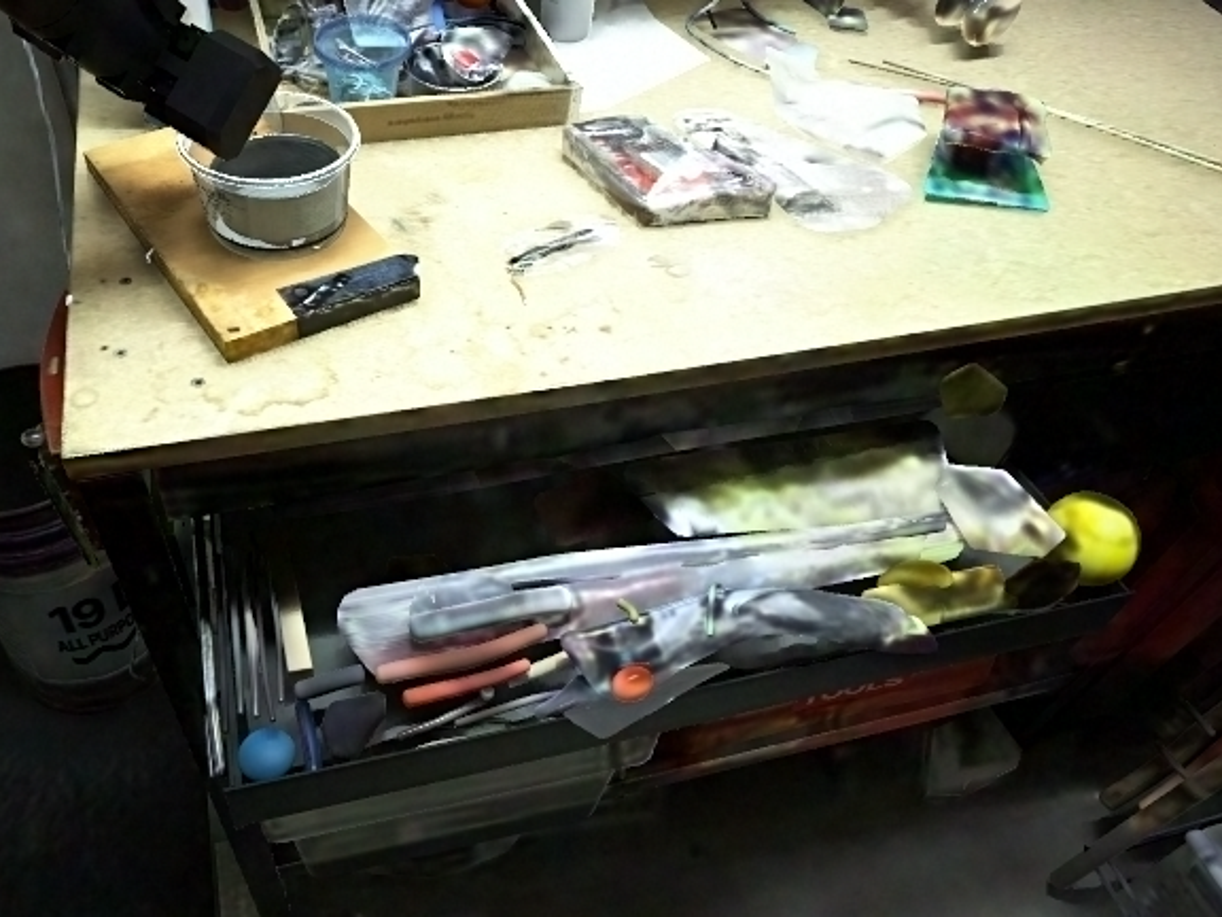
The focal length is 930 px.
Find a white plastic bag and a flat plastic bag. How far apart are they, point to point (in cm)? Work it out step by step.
White plastic bag: at (896, 130), depth ≈ 71.4 cm
Flat plastic bag: at (824, 183), depth ≈ 73.9 cm
Offset across the image ≈ 5.7 cm
Depth offset = 73.9 - 71.4 = 2.5 cm
Straight-line distance = sqrt(offset across the image^2 + depth offset^2) = sqrt(5.7^2 + 2.5^2) = 6.2 cm
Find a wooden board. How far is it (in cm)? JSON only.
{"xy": [329, 279], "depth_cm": 61.3}
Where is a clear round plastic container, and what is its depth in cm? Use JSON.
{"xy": [230, 206], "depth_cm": 58.9}
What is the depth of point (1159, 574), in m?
1.146
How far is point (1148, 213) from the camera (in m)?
0.753
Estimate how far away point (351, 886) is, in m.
1.247
